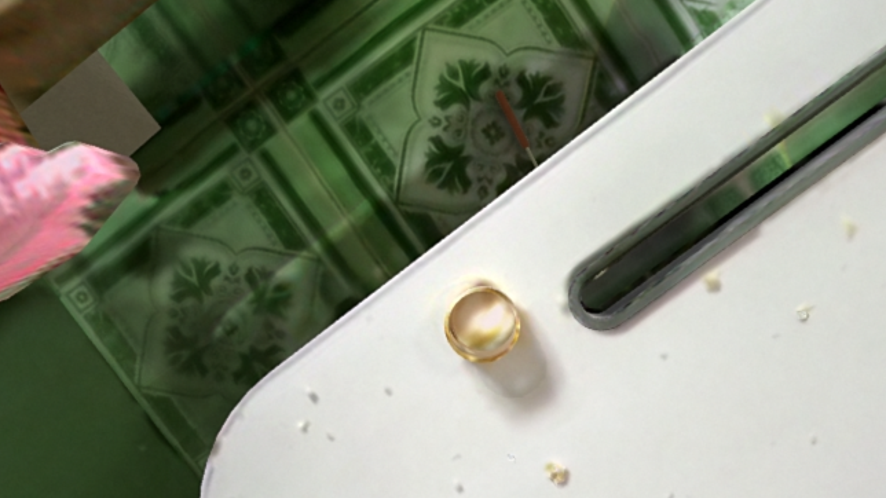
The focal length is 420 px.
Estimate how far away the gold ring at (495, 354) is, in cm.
12.2
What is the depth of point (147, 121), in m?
0.384
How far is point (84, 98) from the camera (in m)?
0.327
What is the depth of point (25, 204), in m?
0.098
